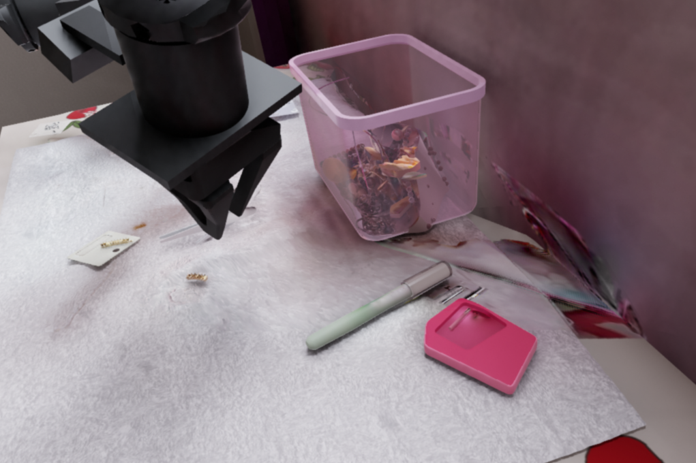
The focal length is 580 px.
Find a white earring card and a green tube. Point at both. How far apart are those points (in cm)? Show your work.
White earring card: at (93, 252), depth ≈ 49.8 cm
Green tube: at (319, 336), depth ≈ 37.6 cm
Gap in the image plane ≈ 21.9 cm
Depth gap = 49.8 - 37.6 = 12.2 cm
Distance = √(gap in the image plane² + depth gap²) = √(21.9² + 12.2²) = 25.1 cm
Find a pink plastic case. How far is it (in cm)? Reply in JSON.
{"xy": [491, 350], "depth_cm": 35.3}
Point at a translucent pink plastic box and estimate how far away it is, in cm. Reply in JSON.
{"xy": [411, 146], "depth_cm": 42.5}
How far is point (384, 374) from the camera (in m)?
0.360
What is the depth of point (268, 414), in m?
0.344
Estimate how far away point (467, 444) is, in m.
0.314
